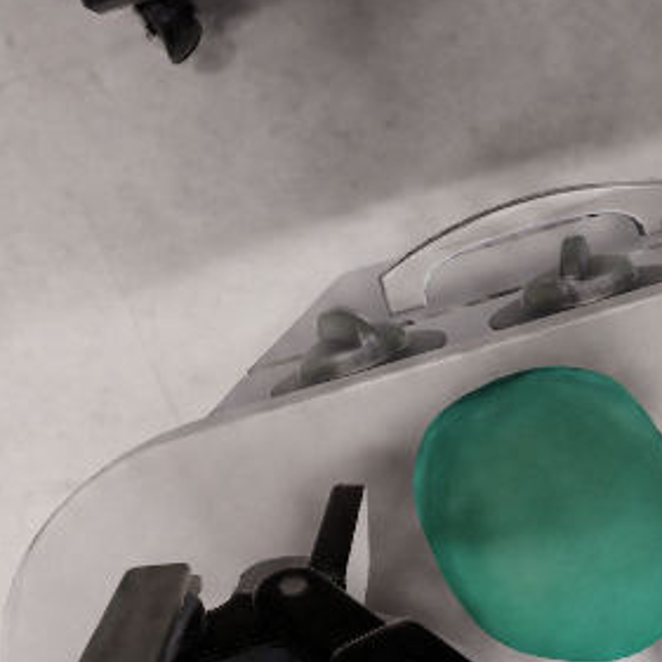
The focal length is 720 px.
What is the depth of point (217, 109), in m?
0.573
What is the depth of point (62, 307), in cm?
62.4
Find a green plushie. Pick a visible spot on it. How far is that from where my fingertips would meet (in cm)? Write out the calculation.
Where the fingertips would meet: pixel (556, 496), depth ≈ 16.9 cm
Green plushie: pixel (578, 559), depth ≈ 13.9 cm
Ahead = object depth - fingertip depth = 13.9 - 16.9 = -3.0 cm
Right of the fingertips ≈ -0.1 cm
Down from the fingertips ≈ 0.8 cm
Total distance = √(ahead² + right² + down²) = √((-3.0)² + (-0.1)² + 0.8²) = 3.1 cm
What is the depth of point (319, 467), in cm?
19.4
